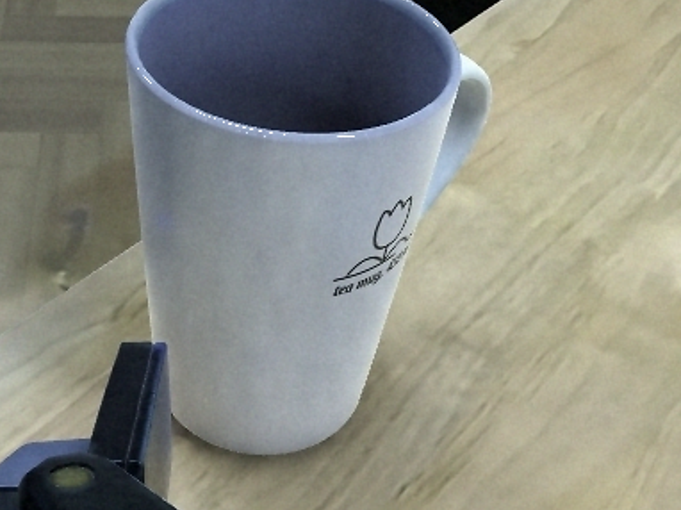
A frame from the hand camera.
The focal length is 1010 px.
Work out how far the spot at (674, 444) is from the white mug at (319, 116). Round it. 16 cm
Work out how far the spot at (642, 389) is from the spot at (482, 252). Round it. 8 cm
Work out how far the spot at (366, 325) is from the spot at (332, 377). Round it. 2 cm
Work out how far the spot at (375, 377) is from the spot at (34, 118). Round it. 135 cm
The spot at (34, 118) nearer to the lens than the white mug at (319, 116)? no
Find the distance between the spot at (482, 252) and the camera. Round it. 40 cm
